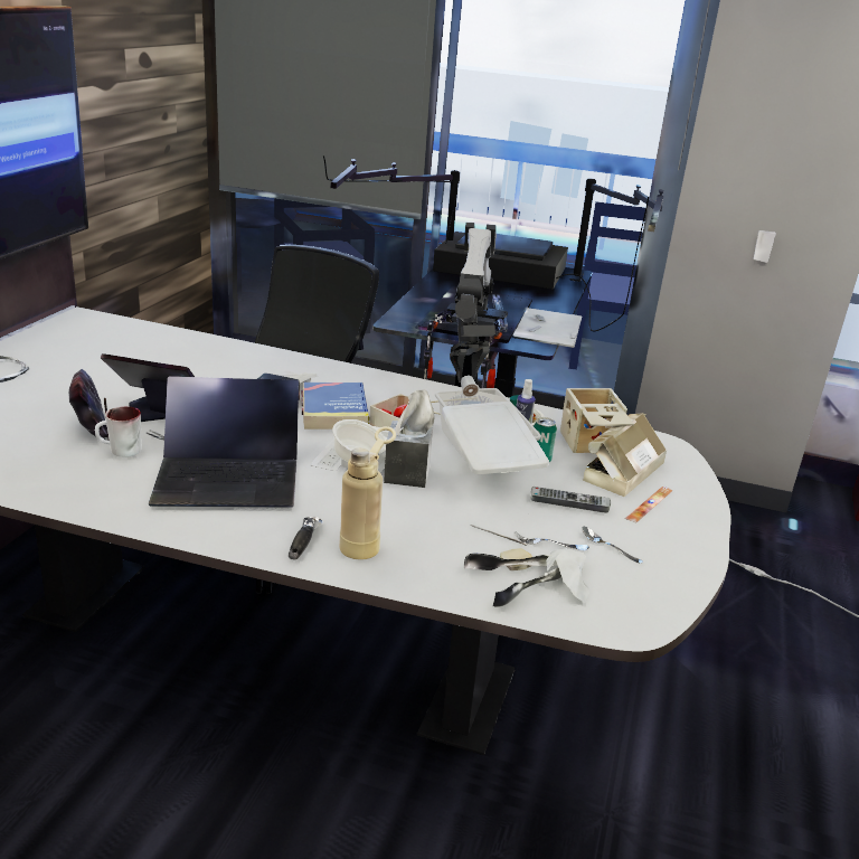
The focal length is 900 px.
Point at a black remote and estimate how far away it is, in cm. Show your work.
Position in the image: (554, 496)
Edges: (530, 493), (610, 505)
Size in the image = √((610 − 530)² + (505 − 493)²) = 81 px
Real size ≈ 20.4 cm
Depth = focal length × real size ÷ size in the image = 900 × 20.4 ÷ 81 = 226.7 cm
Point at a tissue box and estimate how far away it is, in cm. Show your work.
Position in the image: (413, 460)
Edges: (405, 485), (414, 391)
Size in the image = √((414 − 405)² + (485 − 391)²) = 94 px
Real size ≈ 24.8 cm
Depth = focal length × real size ÷ size in the image = 900 × 24.8 ÷ 94 = 237.4 cm
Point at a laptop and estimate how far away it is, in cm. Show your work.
Position in the image: (235, 463)
Edges: (164, 441), (297, 444)
Size in the image = √((297 − 164)² + (444 − 441)²) = 133 px
Real size ≈ 34.4 cm
Depth = focal length × real size ÷ size in the image = 900 × 34.4 ÷ 133 = 232.8 cm
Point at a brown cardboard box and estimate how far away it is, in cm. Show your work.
Position in the image: (640, 441)
Edges: (604, 433), (639, 483)
Size in the image = √((639 − 604)² + (483 − 433)²) = 61 px
Real size ≈ 16.4 cm
Depth = focal length × real size ÷ size in the image = 900 × 16.4 ÷ 61 = 242.0 cm
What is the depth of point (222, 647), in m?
2.849
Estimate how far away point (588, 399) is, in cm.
265.3
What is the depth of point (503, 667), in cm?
284.5
